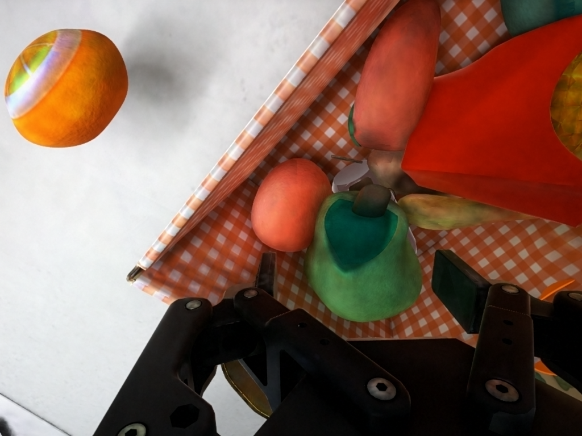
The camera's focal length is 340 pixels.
Work out how far the orange toy fruit at x=57, y=72 is from the camera's viewpoint. (Unit: cm) Answer in JSON. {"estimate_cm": 12.8}
Tell me by how much the orange-red round toy food at x=274, y=200 is farther from the camera than the red toy french fries at x=462, y=150. (Unit: cm) Answer in JSON. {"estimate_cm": 4.4}
The reddish-orange elongated toy food at x=392, y=104 is how far from the green toy fruit at x=382, y=279 (cm)? Answer in JSON. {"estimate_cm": 8.2}
